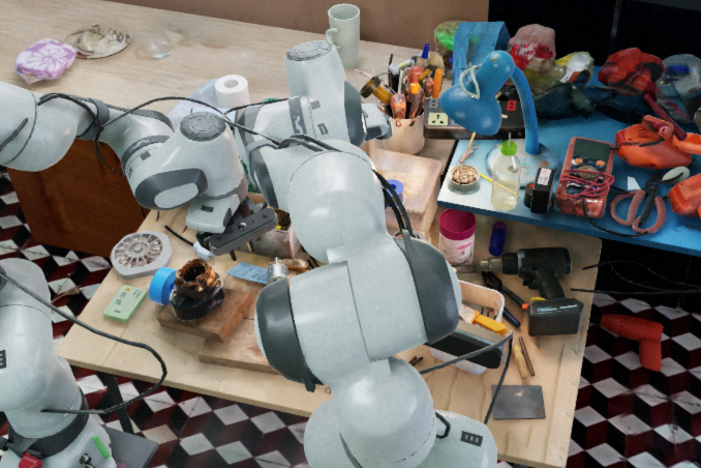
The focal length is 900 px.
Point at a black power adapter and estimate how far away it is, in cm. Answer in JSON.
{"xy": [539, 193], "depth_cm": 172.3}
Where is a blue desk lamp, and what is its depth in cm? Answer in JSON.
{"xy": [464, 109], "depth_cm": 166.4}
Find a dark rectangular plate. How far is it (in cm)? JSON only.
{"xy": [510, 406], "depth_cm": 164.5}
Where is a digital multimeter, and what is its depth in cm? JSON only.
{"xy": [589, 163], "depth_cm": 181.1}
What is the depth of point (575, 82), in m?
2.009
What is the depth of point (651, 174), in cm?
185.5
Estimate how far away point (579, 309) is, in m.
1.744
